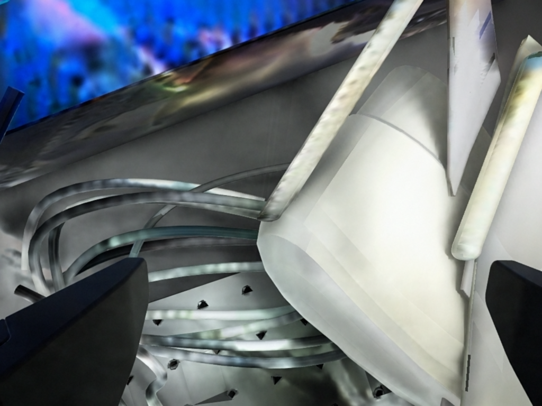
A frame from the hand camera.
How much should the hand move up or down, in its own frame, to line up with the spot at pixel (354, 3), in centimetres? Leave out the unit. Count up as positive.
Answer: 5.8
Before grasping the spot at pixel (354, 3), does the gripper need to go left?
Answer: no
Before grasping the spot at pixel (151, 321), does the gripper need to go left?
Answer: yes
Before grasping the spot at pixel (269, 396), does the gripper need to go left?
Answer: yes
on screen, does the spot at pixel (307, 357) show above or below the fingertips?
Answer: below
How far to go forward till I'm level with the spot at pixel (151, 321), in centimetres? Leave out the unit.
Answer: 13.9
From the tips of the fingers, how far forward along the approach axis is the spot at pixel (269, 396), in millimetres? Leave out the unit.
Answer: 124
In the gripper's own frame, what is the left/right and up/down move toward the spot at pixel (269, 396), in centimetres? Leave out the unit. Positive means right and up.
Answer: -1.1, -14.1
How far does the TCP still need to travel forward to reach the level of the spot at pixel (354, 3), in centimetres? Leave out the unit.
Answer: 12.0
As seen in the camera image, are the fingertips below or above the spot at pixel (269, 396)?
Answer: above
